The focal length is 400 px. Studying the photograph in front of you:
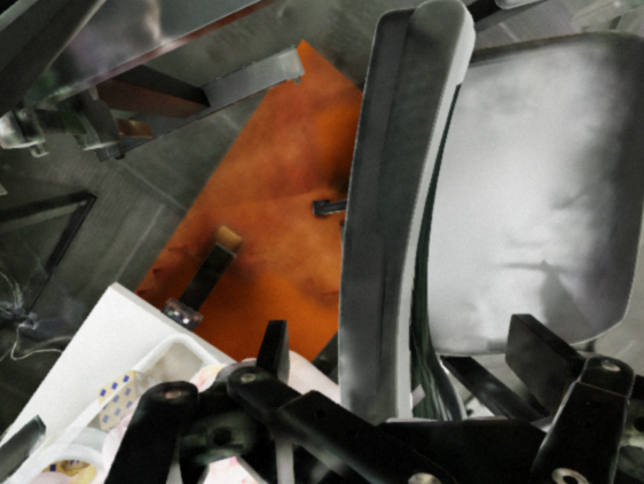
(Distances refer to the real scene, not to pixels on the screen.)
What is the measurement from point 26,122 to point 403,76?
24.0 centimetres

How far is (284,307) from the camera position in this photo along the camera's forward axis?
1337 millimetres

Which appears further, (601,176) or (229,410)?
(601,176)

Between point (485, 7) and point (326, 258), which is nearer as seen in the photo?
point (485, 7)

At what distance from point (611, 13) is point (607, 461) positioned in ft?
4.249

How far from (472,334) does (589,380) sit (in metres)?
0.677

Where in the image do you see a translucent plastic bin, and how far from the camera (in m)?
(78,436), 0.345 m

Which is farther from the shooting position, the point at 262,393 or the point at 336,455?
the point at 262,393

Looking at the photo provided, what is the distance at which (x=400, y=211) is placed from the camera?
0.173 meters

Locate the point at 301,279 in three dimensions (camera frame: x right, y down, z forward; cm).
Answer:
(-6.2, 13.5, 131.6)

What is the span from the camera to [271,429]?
0.297 feet

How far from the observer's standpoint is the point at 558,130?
0.648 m

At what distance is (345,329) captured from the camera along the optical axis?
18.3 centimetres

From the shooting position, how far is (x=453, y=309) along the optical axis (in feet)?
2.381

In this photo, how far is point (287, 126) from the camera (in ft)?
3.979

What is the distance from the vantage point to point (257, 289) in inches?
51.98

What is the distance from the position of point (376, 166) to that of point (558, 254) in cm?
64.9

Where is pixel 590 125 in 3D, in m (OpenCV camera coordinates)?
(0.417, -0.172, 0.644)
